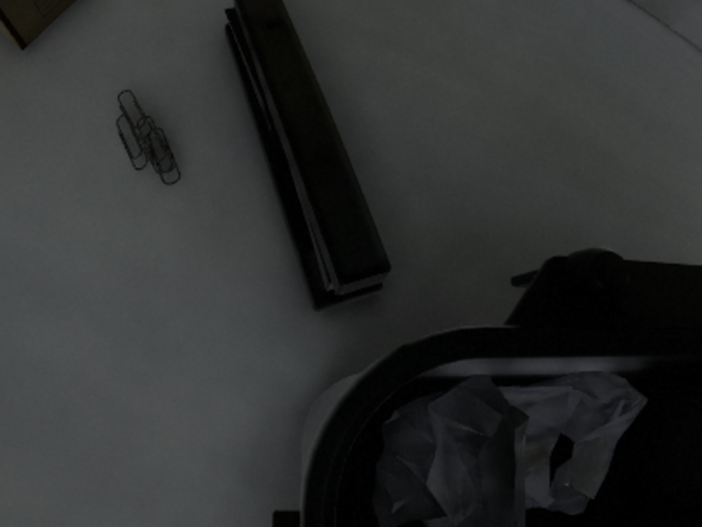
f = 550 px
sensor-to-black stapler located at column 321, row 177 distance: 9.0 inches
d(the white crumpled paper located at column 475, row 448, the black stapler located at column 321, row 177): 5.2 inches
the white crumpled paper located at column 475, row 448 distance from lens: 8.9 inches
nearest pick (the point at column 311, row 54, the point at column 221, row 380): The point at column 221, row 380
the point at column 143, row 144 depth (from camera): 10.6 inches
the point at column 198, row 144 depth value: 11.0 inches
the point at column 489, row 467 observed depth: 7.6 inches
point-to-point distance the point at column 221, row 380–the point at column 143, row 144: 5.0 inches
